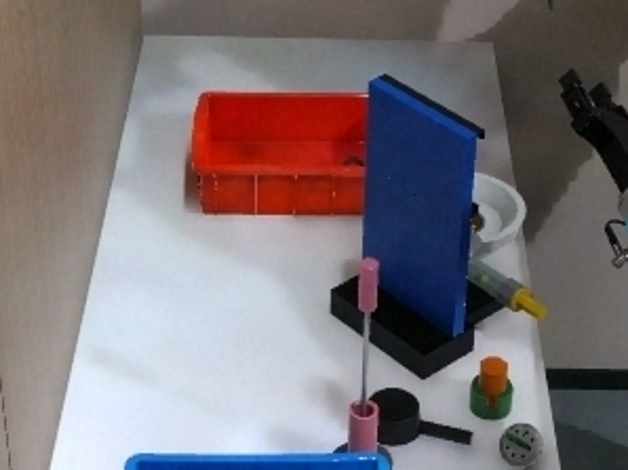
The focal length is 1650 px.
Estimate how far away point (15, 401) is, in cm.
143.6
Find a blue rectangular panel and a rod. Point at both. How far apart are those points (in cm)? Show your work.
Blue rectangular panel: pixel (420, 249), depth ≈ 173.4 cm
Rod: pixel (369, 285), depth ≈ 148.9 cm
Difference in the image plane ≈ 5.7 cm
Depth difference = 173.4 − 148.9 = 24.5 cm
Straight-line distance = √(difference in the image plane² + depth difference²) = √(5.7² + 24.5²) = 25.2 cm
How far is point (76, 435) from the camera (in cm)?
164.9
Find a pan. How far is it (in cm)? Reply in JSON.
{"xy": [401, 405], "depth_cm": 165.6}
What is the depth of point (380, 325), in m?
1.76
